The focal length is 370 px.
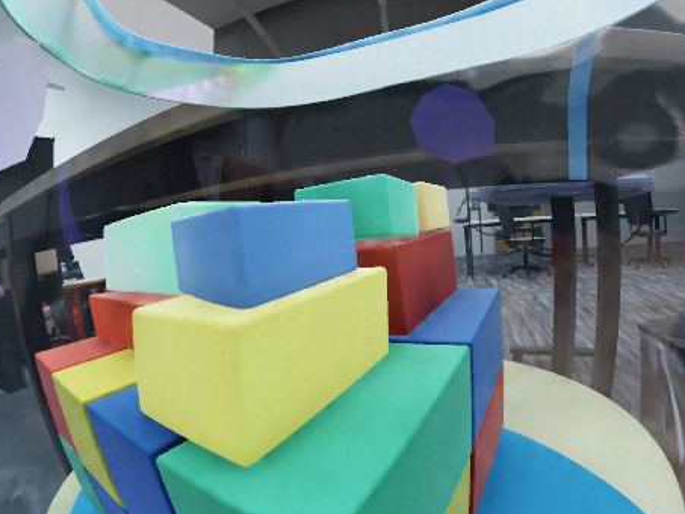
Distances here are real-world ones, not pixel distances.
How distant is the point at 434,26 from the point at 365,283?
212mm

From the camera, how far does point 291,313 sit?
63mm

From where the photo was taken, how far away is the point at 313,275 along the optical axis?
3.04 inches

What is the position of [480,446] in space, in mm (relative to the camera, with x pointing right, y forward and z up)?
(45, 105, -63)

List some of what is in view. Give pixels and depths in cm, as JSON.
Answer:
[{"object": "green block", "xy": [375, 449], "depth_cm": 5.2}, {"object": "blue block", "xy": [227, 260], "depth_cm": 6.2}, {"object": "yellow block", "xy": [201, 374], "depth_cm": 5.6}]

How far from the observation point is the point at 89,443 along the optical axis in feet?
0.259

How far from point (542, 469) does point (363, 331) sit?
0.123 metres

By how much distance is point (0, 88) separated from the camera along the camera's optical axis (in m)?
0.089

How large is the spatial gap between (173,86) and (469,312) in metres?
0.272

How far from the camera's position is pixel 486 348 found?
0.115 m

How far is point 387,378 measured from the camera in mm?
79

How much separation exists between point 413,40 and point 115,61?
20.6 centimetres

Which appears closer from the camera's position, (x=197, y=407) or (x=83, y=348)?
(x=197, y=407)

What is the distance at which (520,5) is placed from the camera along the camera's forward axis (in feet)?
0.509

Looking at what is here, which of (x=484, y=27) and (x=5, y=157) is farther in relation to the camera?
(x=484, y=27)

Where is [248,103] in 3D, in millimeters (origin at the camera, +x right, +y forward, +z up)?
(-80, 286, 130)

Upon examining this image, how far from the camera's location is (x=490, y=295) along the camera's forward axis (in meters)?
0.144

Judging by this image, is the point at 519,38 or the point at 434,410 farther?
the point at 519,38
